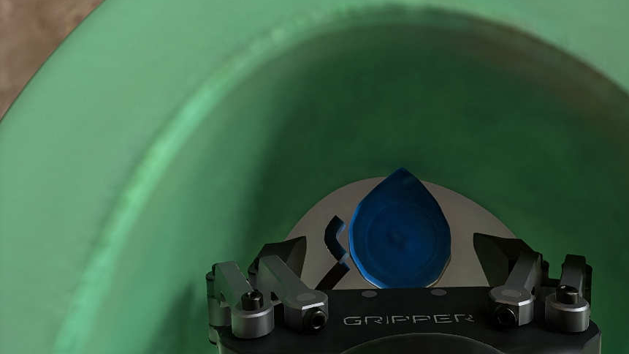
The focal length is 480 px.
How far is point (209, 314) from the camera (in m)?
0.157
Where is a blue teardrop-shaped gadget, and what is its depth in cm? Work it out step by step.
Location: (400, 215)
Edges: (325, 229), (449, 226)
Size in the image = √((449 − 325)² + (229 − 226)²) = 124 px
Real size ≈ 6.0 cm
Distance from the camera = focal length × real size ÷ size in the image = 480 × 6.0 ÷ 124 = 23.2 cm
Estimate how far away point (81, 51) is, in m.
0.134
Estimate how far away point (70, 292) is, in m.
0.113
